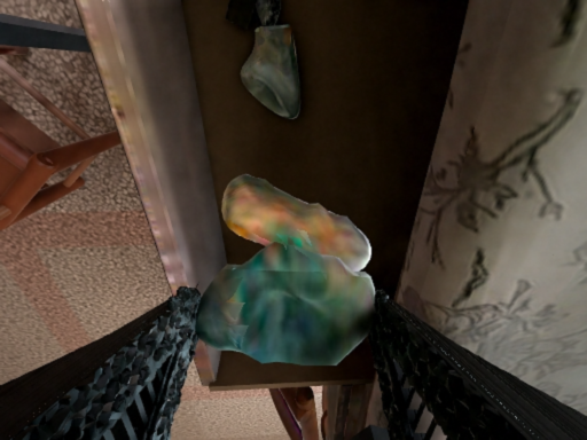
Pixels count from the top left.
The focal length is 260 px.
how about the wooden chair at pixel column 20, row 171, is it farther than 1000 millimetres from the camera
No
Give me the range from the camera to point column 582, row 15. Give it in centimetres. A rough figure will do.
9 centimetres, roughly.
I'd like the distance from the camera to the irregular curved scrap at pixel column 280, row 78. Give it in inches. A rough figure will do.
About 11 inches.
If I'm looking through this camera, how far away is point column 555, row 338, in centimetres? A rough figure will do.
That's 17 centimetres.
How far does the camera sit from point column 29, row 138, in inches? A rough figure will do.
Approximately 26 inches.
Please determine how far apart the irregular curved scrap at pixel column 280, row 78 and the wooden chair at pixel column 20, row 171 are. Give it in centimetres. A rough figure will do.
They're about 73 centimetres apart.
